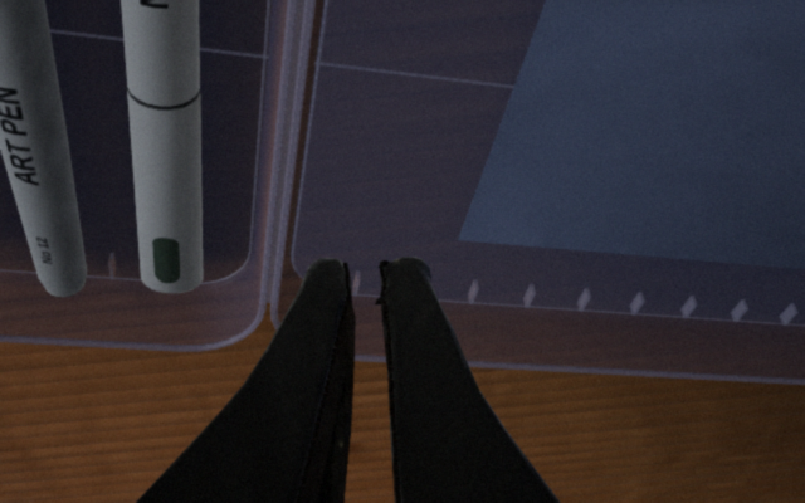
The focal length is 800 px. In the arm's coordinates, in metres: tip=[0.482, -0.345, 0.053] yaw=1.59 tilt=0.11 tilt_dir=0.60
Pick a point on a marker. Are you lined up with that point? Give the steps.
Marker: at (174, 49)
Where the gripper would land: (362, 85)
Offset right in the image ≈ -0.030 m
Offset up in the image ≈ 0.019 m
Image right, in the arm's axes = (cos(yaw), sin(yaw)) = (cos(1.59), sin(1.59)) = (-0.019, 1.000)
Image up, in the arm's axes = (-sin(yaw), cos(yaw)) = (-1.000, -0.019)
Move = offset right · image right + offset up · image up = -0.030 · (-0.019, 1.000) + 0.019 · (-1.000, -0.019) = (-0.018, -0.030) m
New position = tip + move = (0.482, -0.345) + (-0.018, -0.030) = (0.464, -0.375) m
Length of the move = √((-0.018)² + (-0.030)²) = 0.035 m
Lined up (within 0.02 m)? 0.035 ≥ 0.02, so no
